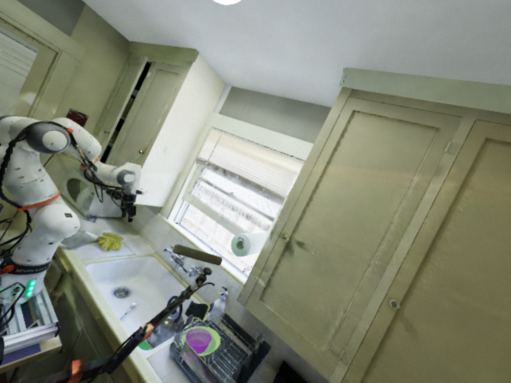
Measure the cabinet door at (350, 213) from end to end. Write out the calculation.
Real size ≈ 108.1 cm
Opposite edges: (285, 343), (405, 107)
Apparent size = sqrt((405 - 285)^2 + (343 - 107)^2) = 265 px
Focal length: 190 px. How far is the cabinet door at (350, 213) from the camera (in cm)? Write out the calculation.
Depth = focal length * real size / apparent size = 190 * 108.1 / 265 = 77.5 cm
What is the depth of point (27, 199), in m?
0.670
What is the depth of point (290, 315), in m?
0.816
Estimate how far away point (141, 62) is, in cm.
156.5
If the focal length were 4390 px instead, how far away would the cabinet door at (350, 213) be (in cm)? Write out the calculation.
Depth = focal length * real size / apparent size = 4390 * 108.1 / 265 = 1790.8 cm
